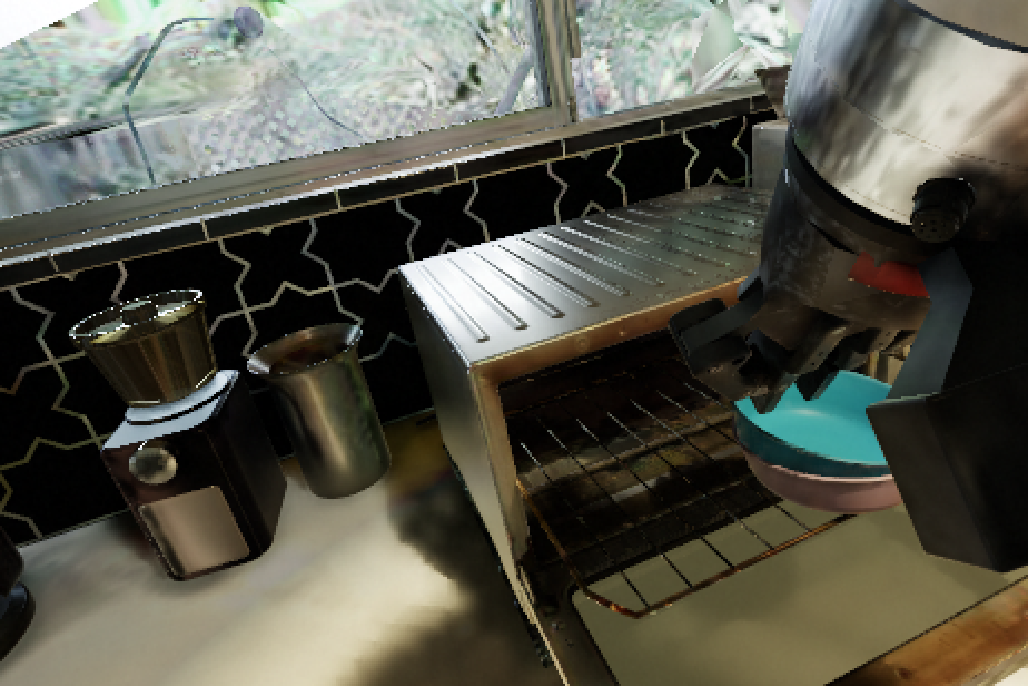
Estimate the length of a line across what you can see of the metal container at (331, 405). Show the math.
Physical size ≈ 21.3 cm
Edge pixels: (295, 332), (372, 485)
Size in pixels = √((372 - 295)² + (485 - 332)²) = 171 px
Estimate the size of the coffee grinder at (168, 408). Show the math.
Physical size ≈ 29.0 cm
Edge pixels: (124, 302), (234, 565)
Size in pixels = √((234 - 124)² + (565 - 302)²) = 285 px
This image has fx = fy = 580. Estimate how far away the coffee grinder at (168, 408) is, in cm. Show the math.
Depth = focal length · physical size / size in pixels = 580 · 29.0 / 285 = 59.0 cm
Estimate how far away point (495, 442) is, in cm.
39.3
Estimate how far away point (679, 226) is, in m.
0.577
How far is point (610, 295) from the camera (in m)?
0.437
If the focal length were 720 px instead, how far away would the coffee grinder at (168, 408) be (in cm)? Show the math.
Depth = focal length · physical size / size in pixels = 720 · 29.0 / 285 = 73.3 cm
